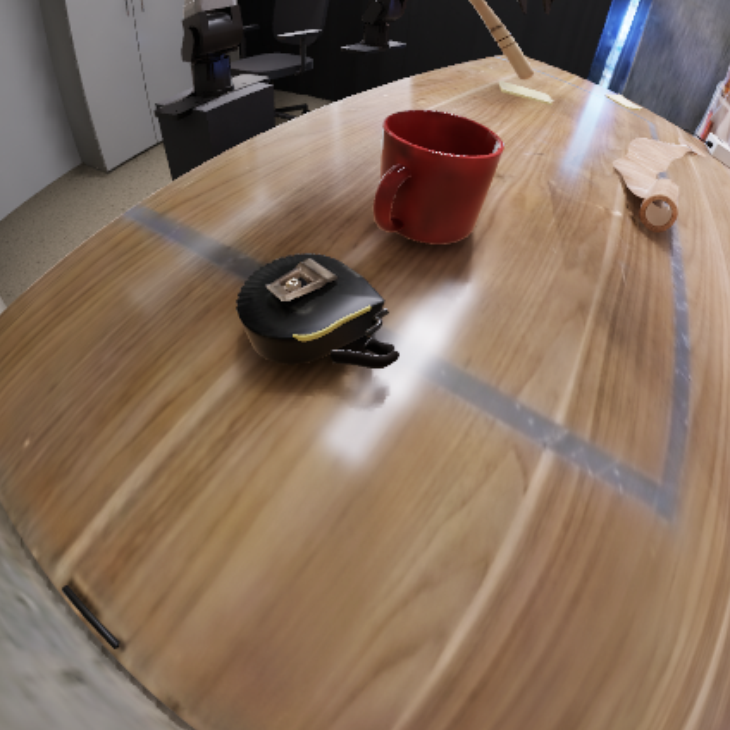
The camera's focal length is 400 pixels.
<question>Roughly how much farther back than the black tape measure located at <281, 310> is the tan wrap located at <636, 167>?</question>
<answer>25.1 cm.</answer>
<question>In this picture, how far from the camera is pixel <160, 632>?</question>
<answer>13.8 cm.</answer>
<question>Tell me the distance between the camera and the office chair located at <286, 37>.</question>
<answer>154.9 cm.</answer>
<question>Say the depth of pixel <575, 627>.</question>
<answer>14.8 cm.</answer>
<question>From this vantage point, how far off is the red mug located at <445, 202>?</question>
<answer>25.3 cm.</answer>
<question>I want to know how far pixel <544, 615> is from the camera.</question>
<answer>15.2 cm.</answer>
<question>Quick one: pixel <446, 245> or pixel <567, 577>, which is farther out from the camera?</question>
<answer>Pixel <446, 245>.</answer>
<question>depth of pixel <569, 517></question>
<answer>18.1 cm.</answer>
